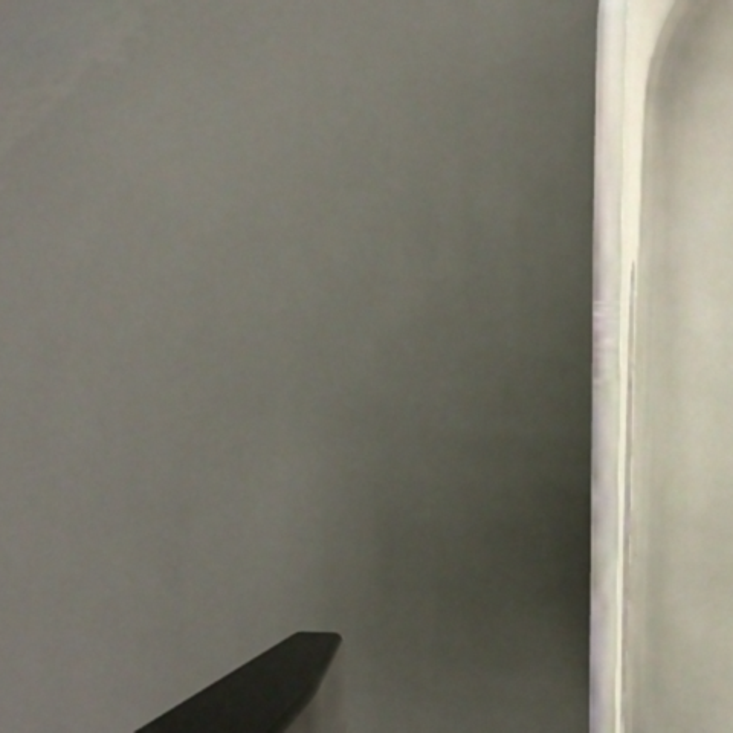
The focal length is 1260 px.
pixel [153, 283] side-to-side offset from the fingertips: 74 mm to the left
gripper approach offset of pixel [133, 570]: 111 mm
gripper tip distance to pixel [387, 539]: 120 mm
